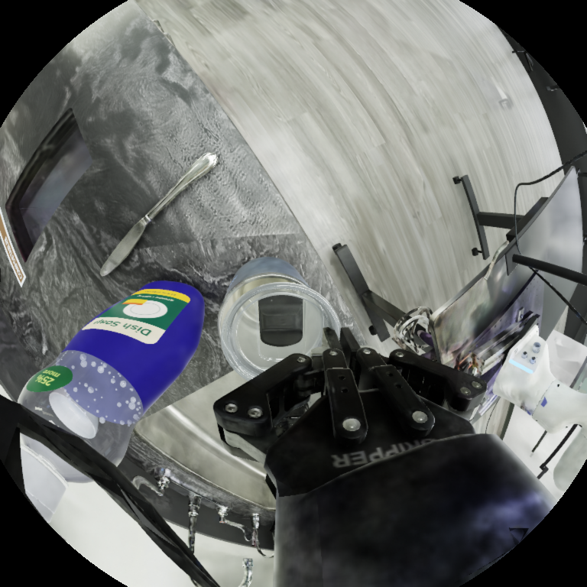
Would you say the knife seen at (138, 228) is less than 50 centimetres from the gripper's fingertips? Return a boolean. true
